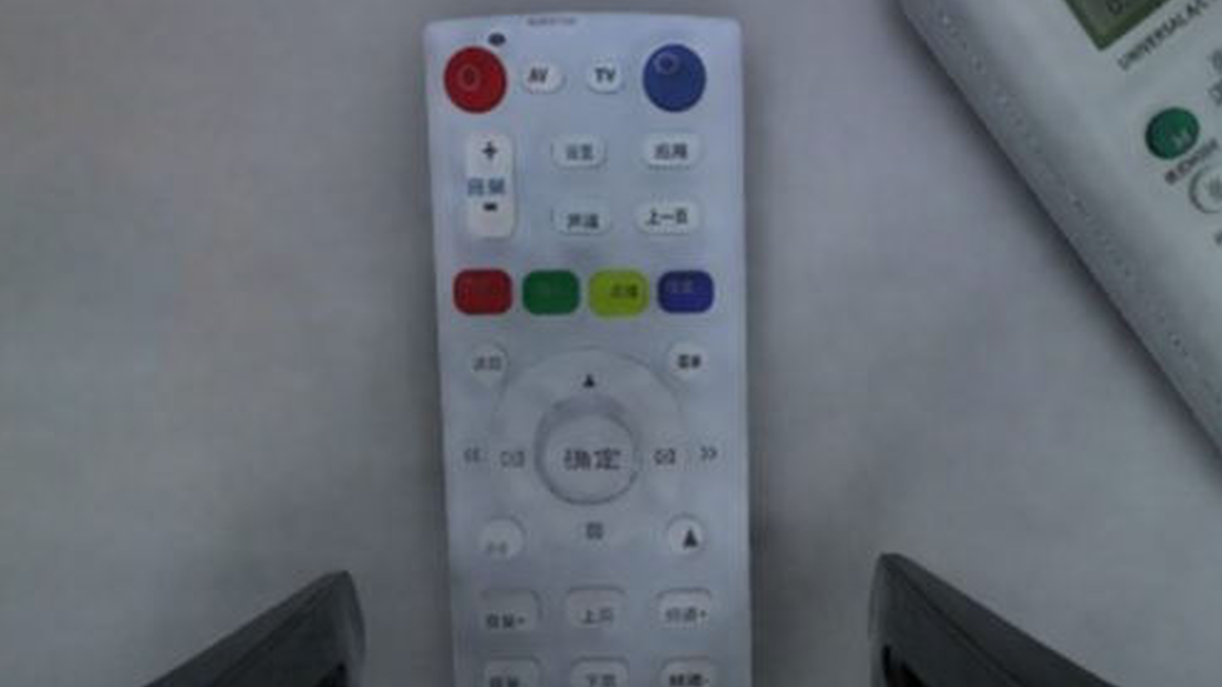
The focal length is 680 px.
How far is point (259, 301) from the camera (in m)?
0.124
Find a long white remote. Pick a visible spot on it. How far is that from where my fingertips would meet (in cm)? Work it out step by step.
Where the fingertips would meet: at (613, 604), depth ≈ 9.7 cm
Long white remote: at (563, 425), depth ≈ 10.5 cm
Forward = object depth − fingertip depth = 10.5 − 9.7 = 0.8 cm
Right of the fingertips ≈ -0.8 cm
Down from the fingertips ≈ -2.4 cm
Distance = √(forward² + right² + down²) = √(0.8² + (-0.8)² + (-2.4)²) = 2.7 cm
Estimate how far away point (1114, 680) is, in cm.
13.6
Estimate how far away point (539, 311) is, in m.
0.104
